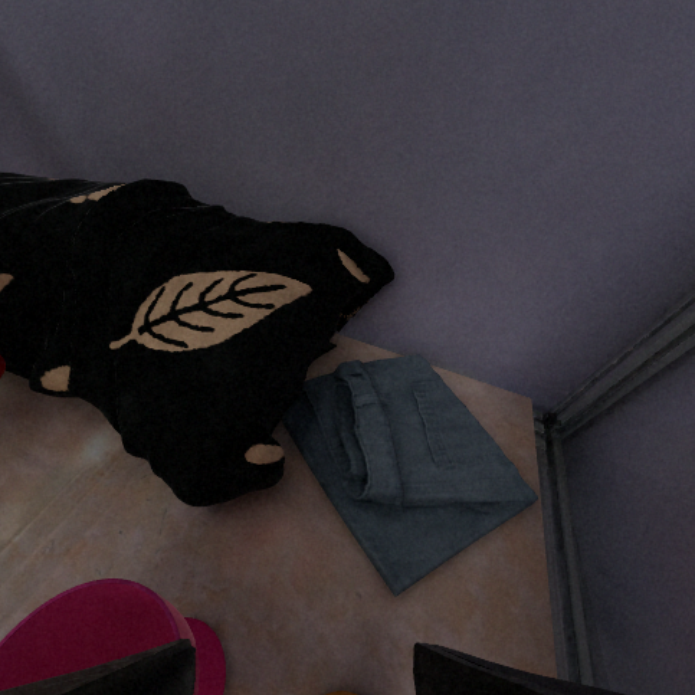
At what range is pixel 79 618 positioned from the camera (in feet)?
0.419

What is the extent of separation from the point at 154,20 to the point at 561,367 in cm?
66.9

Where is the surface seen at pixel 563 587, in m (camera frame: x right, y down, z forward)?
(0.231, 0.273, 0.366)

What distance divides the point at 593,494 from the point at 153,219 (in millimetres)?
616

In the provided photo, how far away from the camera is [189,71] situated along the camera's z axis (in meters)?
0.381

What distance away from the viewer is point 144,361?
26.3 cm

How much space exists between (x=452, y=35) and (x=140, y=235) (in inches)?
13.30

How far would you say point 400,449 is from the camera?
0.372 m

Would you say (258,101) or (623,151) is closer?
(623,151)

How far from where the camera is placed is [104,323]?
27.1 cm

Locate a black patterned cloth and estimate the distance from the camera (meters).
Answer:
(200,307), 0.281 meters

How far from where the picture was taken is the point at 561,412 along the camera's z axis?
1.608 feet

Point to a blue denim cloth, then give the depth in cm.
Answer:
(399, 462), 35.9 cm

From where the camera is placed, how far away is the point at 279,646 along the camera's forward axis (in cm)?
22.8

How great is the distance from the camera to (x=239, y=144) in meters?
0.417

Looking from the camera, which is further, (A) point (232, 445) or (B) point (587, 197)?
(B) point (587, 197)

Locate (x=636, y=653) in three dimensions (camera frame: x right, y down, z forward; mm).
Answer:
(251, 279, 300)

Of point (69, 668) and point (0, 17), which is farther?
point (0, 17)

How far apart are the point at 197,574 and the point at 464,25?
54.1cm
